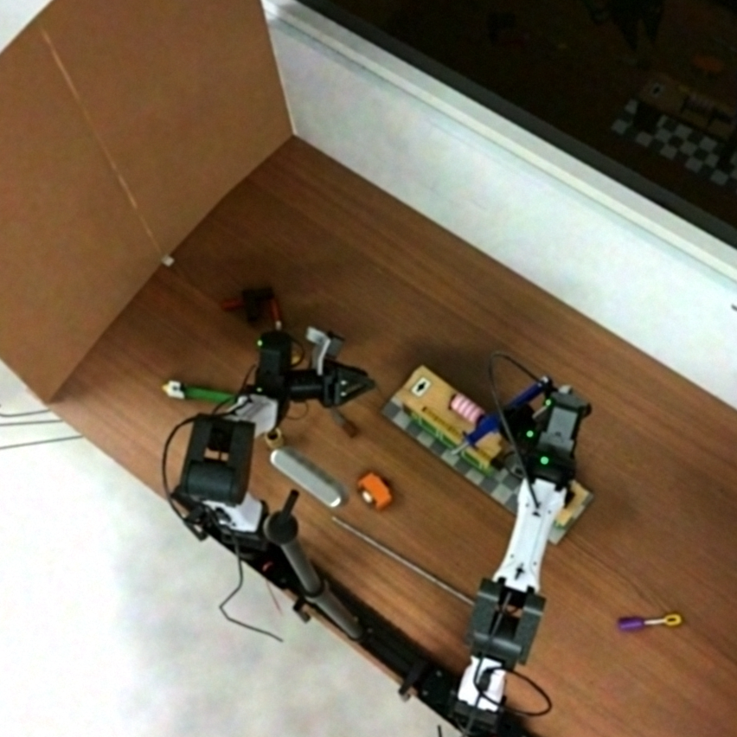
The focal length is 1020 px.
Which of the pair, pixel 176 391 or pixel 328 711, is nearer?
pixel 176 391

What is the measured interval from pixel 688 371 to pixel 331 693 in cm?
119.7

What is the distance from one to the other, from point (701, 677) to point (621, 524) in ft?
0.975

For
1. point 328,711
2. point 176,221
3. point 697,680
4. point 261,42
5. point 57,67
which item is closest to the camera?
point 57,67

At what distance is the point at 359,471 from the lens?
196.7cm

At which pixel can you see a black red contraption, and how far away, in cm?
(249, 309), 207.8 cm

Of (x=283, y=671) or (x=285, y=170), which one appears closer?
(x=285, y=170)

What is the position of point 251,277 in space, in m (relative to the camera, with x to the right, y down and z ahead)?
(-0.246, -0.192, 2.148)

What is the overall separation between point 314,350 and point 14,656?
134.3 centimetres

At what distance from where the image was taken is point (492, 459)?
1832mm

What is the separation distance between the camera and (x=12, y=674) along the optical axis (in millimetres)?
2587

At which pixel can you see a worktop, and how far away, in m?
(440, 404), 1.889 m

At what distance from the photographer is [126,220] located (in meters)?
1.978

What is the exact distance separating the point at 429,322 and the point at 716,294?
594 mm

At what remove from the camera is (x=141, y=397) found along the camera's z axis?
2058 mm

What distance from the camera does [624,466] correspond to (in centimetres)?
193.5

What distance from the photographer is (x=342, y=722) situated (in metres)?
2.488

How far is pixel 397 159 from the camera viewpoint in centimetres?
206.1

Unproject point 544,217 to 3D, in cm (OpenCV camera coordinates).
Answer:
(32.2, -27.6, 186.7)
